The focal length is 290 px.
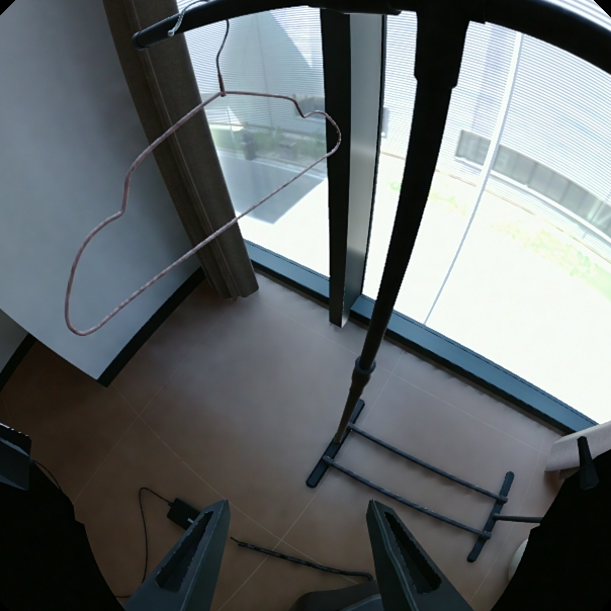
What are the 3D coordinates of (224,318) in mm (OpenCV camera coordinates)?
(-375, 58, 1305)

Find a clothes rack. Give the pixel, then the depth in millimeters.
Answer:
(441, 47), 82 millimeters

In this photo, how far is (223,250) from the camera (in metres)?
1.080

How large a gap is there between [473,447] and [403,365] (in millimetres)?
449

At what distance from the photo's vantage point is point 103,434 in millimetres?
997

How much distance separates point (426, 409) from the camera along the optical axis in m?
1.005

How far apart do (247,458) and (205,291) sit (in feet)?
2.710

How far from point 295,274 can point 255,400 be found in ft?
1.939

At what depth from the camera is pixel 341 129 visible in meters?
0.552

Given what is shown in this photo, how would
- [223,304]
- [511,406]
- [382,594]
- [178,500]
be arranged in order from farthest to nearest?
[223,304]
[511,406]
[178,500]
[382,594]

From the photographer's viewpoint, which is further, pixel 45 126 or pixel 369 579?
pixel 369 579

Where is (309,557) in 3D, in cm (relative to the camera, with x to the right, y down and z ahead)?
(1.3, 85.9, 73.0)

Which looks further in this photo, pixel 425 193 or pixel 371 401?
pixel 371 401

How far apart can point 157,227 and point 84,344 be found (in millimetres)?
578

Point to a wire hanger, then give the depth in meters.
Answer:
(125, 194), 0.172 meters

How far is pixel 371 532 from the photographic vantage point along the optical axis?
0.089m

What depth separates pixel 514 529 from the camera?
66.8 cm

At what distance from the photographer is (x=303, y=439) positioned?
0.983m

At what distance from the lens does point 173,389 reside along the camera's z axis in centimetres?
111.7
